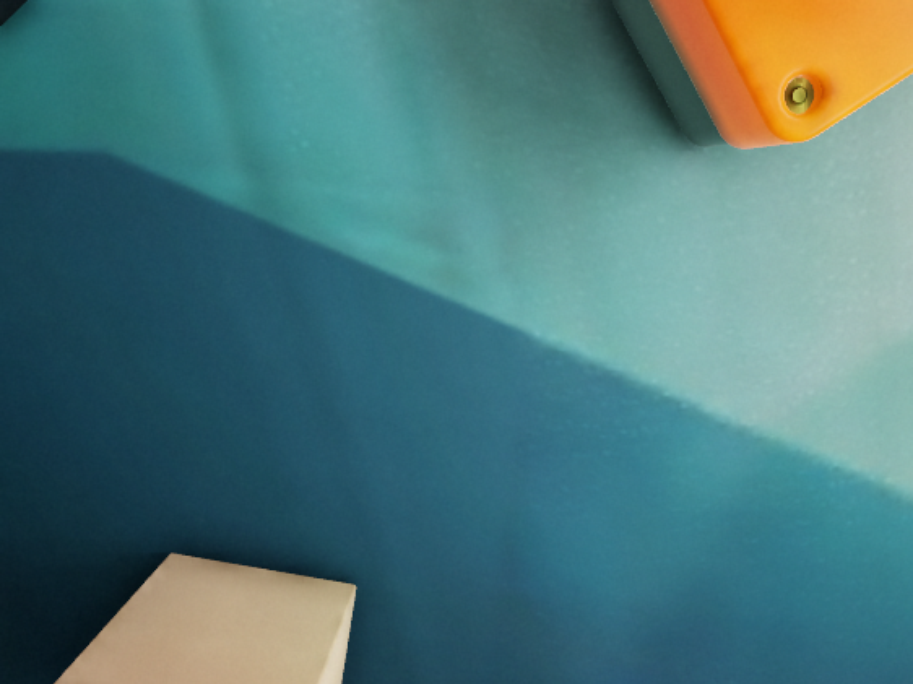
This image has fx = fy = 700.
1. Would a move to the left bring the gripper in line with the spot at pixel x=361, y=371? (Y/N)
Y
2. How far must the fingertips go to be at the spot at pixel x=192, y=265 in centimetres?
17.1 centimeters
3. How far does the TCP still need to travel forward to reach the level of the spot at pixel x=361, y=371 in centimetres?
13.4 centimeters
4. Would you say the spot at pixel x=406, y=506 is left or right of the gripper?
left
